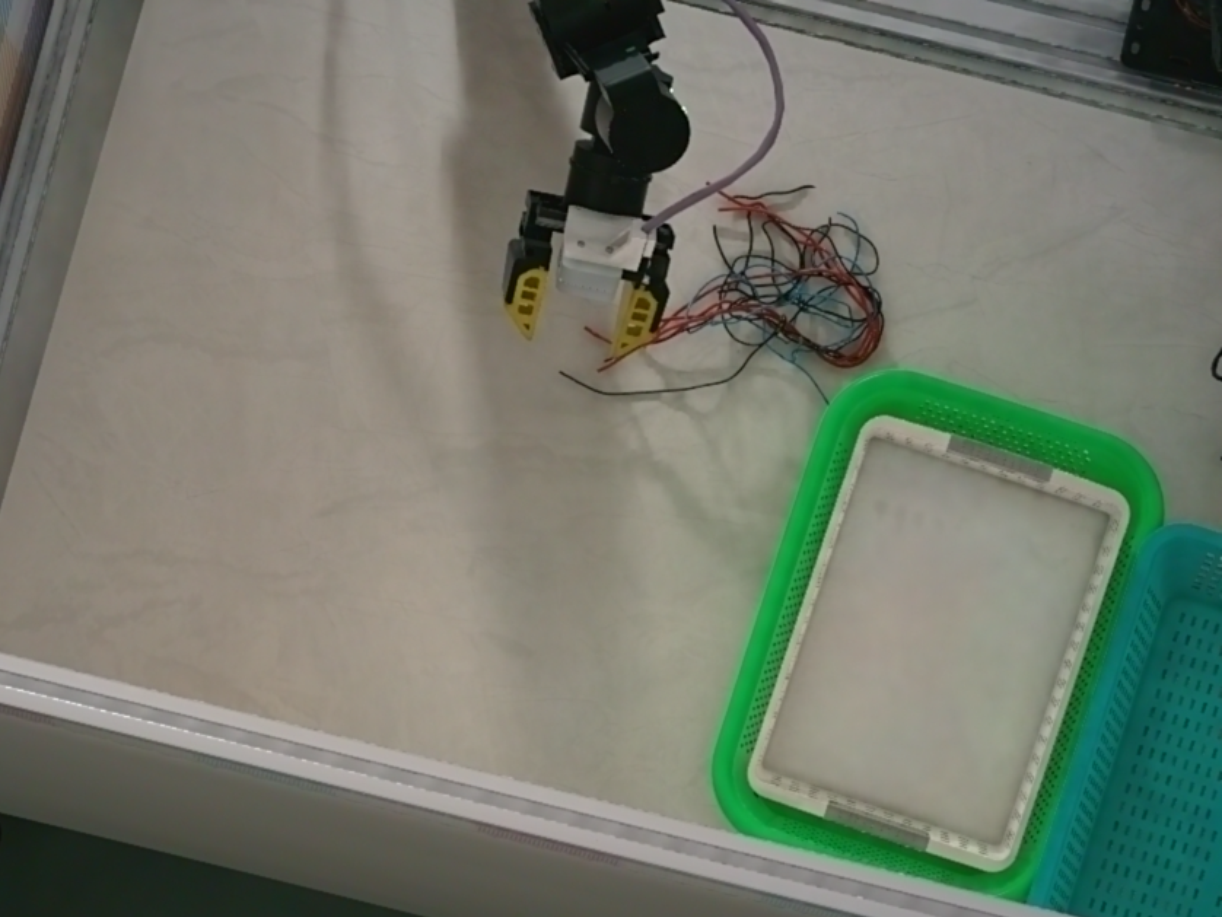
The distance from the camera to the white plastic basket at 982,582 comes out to 14 ft.
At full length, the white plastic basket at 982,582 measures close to 1 ft.
